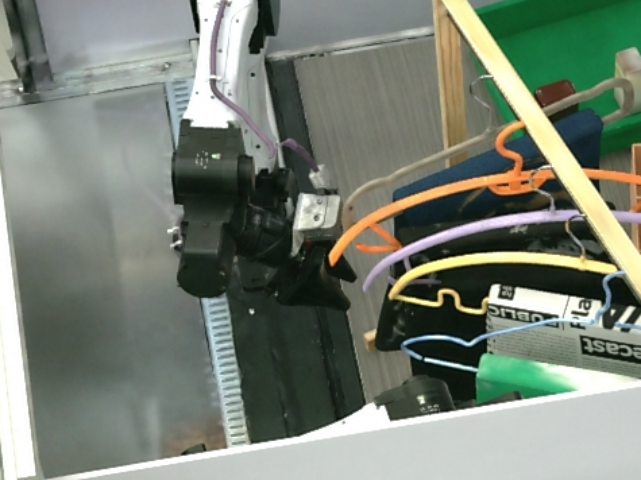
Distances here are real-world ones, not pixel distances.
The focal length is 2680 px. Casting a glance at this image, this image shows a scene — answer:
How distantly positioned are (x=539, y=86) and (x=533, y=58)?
0.414 feet

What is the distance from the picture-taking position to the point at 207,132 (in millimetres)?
2843

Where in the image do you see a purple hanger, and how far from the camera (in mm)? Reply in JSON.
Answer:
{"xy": [429, 242], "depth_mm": 2739}

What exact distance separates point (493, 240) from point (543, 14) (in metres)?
0.734

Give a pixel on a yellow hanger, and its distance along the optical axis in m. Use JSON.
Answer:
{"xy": [559, 260], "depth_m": 2.661}

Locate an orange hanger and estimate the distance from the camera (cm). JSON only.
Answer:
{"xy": [352, 233], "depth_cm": 276.5}

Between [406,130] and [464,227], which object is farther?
[406,130]

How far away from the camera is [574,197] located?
2574 mm

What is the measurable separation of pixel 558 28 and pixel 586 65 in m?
0.071

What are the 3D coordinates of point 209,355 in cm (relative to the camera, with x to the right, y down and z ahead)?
(-13.4, 14.0, 325.5)

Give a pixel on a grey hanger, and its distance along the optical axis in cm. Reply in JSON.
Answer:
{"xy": [463, 147], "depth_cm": 276.5}

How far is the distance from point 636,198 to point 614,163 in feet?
0.500

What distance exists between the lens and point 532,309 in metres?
2.727

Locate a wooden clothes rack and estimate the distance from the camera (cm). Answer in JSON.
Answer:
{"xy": [448, 4], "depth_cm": 272.5}

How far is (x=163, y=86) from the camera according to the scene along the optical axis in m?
3.466

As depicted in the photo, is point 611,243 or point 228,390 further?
point 228,390

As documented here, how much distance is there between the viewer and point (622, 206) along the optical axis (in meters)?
3.293

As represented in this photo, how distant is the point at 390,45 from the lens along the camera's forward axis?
348.6 cm

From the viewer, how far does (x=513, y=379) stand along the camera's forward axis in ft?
8.903

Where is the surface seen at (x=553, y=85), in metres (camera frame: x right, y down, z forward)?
(0.290, -0.192, 3.319)

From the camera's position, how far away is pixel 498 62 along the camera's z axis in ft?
8.778

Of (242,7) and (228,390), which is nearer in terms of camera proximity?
(242,7)
